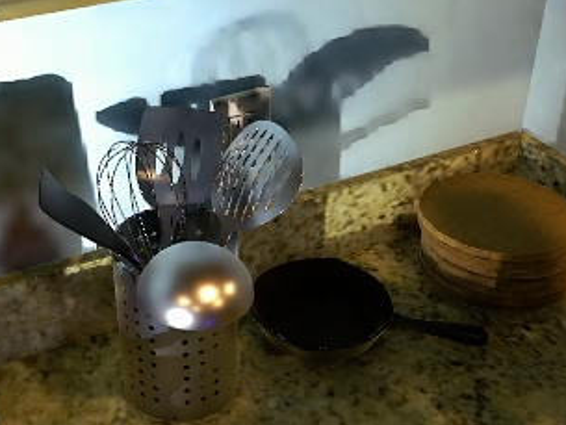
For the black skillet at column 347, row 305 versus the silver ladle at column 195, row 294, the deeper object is the black skillet.
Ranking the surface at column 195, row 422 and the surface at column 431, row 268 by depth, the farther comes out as the surface at column 431, row 268.
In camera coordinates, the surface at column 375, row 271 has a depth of 1060 mm.
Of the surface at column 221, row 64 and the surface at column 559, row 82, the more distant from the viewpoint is the surface at column 559, row 82.
